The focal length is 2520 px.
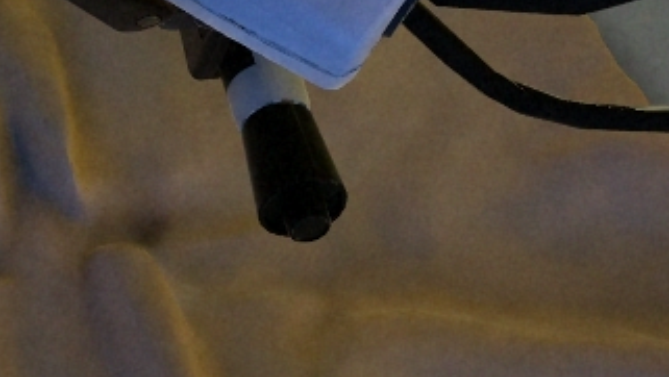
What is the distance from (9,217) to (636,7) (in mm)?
182

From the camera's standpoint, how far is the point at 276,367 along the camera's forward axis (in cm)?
55.8

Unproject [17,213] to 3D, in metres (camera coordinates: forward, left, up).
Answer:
(0.587, 0.074, -0.006)

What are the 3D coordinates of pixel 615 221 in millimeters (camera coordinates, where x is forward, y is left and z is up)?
(614, -68, -8)

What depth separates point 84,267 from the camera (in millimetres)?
577

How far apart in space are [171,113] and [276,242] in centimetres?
4.1

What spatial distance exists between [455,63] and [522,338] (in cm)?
18.7

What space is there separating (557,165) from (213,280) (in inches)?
3.70

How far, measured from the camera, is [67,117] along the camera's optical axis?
0.588 meters

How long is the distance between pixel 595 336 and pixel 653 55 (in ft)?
0.333

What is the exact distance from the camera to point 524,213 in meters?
0.613

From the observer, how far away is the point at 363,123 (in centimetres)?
62.4

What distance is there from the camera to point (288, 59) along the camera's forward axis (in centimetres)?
35.1

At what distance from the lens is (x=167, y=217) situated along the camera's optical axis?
595mm

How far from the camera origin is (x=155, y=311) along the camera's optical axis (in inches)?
21.62

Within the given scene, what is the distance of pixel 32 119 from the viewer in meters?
0.589

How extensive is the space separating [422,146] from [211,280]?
0.234 feet

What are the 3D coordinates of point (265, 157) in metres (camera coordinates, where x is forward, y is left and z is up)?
(0.524, 0.014, 0.006)
